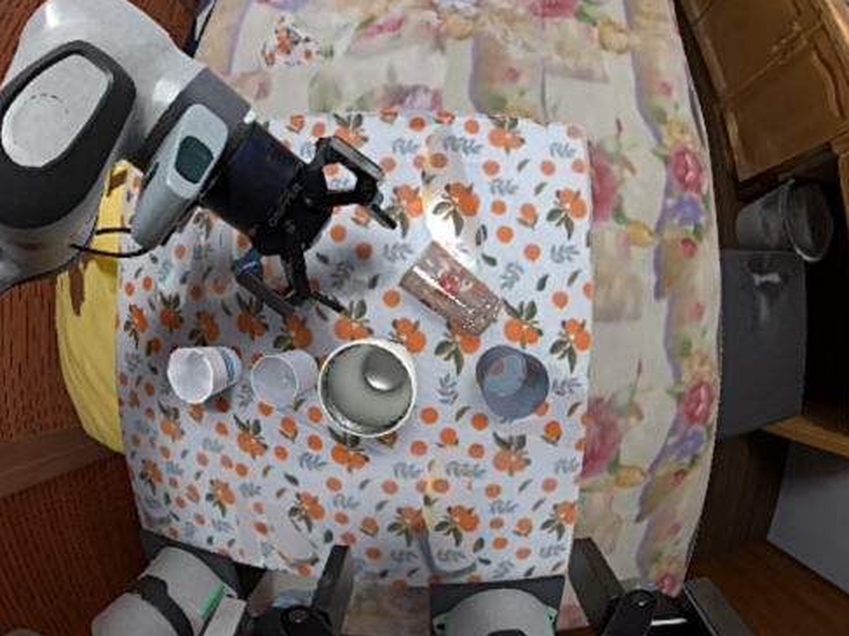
Lining up with the translucent plastic cup seen at (302,375) — what's the left/right and up/down move for the gripper in cm? Tell me briefly. -> That's 15.4 cm left and 0.5 cm up.
my fingertips and the cream tumbler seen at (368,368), less than 60 cm apart? -> Yes
Up or down relative to the camera picture to get the arm pointing at the translucent floral cup seen at (431,288)? Tell me briefly. -> Up, in the image.
How far are the pincers' tips from the blue plastic cup seen at (516,387) in cm? Tell me briefly. -> It's 33.3 cm.
Could you estimate how far the white paper cup seen at (203,380) is from the camera in cm? Tell me briefly. -> 43.5 cm.
displacement to the spot at pixel (419,363), fingertip origin, gripper axes
Give it in cm. Tell me briefly. -> Go 2.8 cm left, 1.0 cm up and 32.8 cm forward.
